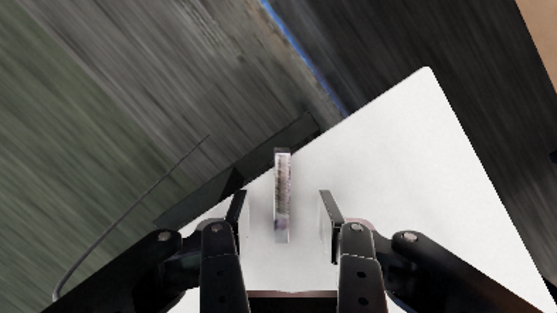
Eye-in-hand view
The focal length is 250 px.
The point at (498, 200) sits 154 mm from the camera.
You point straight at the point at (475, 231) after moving 123 mm to the right and 23 mm down.
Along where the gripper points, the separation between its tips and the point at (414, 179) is 7 mm.
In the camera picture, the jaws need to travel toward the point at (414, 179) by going up.
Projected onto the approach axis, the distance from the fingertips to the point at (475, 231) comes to 7 mm.
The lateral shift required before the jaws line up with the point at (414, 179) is 79 mm to the right.
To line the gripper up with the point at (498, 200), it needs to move 133 mm to the right.
